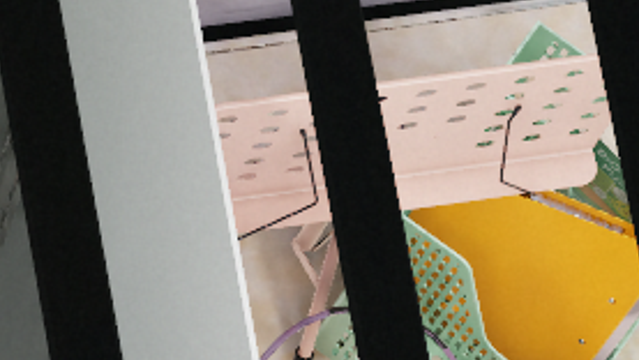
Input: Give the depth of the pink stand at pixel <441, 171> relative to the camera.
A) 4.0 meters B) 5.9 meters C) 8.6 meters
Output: A
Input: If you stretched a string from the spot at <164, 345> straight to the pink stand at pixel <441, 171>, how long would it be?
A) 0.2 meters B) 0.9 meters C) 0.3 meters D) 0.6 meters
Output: C
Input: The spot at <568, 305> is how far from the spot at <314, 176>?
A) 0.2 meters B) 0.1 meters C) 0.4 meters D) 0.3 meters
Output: C
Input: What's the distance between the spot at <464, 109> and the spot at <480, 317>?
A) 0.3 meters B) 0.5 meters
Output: B
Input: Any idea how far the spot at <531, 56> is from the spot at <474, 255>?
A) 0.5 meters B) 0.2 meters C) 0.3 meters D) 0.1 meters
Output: B
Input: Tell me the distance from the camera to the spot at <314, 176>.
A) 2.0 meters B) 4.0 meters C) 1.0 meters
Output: B
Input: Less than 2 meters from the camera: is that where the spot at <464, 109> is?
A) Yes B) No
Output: B
